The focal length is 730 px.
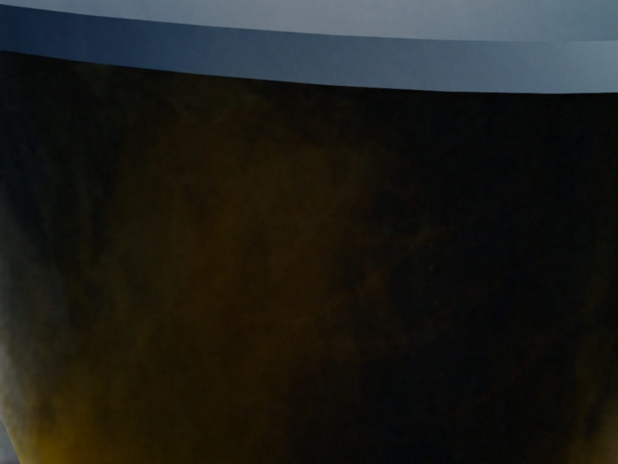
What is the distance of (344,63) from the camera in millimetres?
21

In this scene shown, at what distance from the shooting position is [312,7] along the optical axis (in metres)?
0.024

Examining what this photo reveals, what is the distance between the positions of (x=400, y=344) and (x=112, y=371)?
0.013 meters

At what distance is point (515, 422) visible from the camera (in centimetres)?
2.9

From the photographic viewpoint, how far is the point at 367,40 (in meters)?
0.021

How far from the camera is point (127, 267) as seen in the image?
28 millimetres

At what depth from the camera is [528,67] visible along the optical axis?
0.021 metres

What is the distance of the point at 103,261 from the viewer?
0.092 ft

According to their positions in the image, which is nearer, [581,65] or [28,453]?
[581,65]

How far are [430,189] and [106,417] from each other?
20 millimetres

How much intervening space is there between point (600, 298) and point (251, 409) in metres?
0.015

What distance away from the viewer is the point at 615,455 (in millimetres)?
32

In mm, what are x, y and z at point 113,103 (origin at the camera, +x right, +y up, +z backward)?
(-6, 4, -23)

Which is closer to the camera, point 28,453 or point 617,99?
point 617,99

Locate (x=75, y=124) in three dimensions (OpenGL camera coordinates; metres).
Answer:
(-0.008, 0.004, -0.024)

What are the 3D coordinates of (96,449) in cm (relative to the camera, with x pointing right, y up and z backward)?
(-1.1, -1.1, -3.6)

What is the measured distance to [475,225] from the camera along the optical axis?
2.3cm
